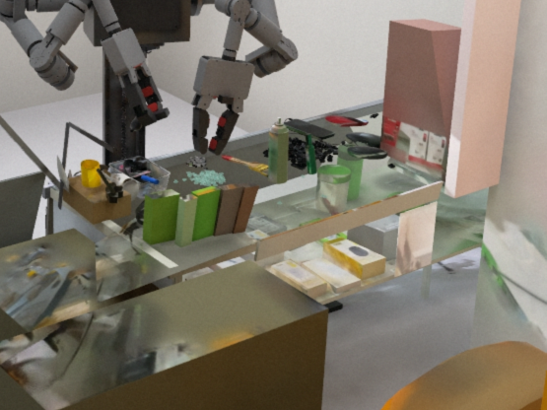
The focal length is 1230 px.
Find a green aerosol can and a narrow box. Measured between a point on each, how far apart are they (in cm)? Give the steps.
Green aerosol can: pixel (281, 163), depth ~ 372.6 cm
Narrow box: pixel (185, 216), depth ~ 328.8 cm
Gap in the image plane ~ 30.0 cm
Depth gap = 372.6 - 328.8 = 43.8 cm
Total distance = sqrt(gap in the image plane**2 + depth gap**2) = sqrt(30.0**2 + 43.8**2) = 53.1 cm
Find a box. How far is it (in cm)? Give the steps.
Location: (230, 206)
Edges: (225, 234), (230, 184)
Apparent size = sqrt((230 - 225)**2 + (234 - 184)**2) = 50 px
Real size ~ 14.6 cm
Distance = focal length * real size / apparent size = 1230 * 14.6 / 50 = 359.2 cm
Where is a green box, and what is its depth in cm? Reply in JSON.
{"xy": [209, 219], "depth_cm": 336.6}
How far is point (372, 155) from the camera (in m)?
3.95
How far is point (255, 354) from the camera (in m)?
2.97
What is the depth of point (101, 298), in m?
3.05
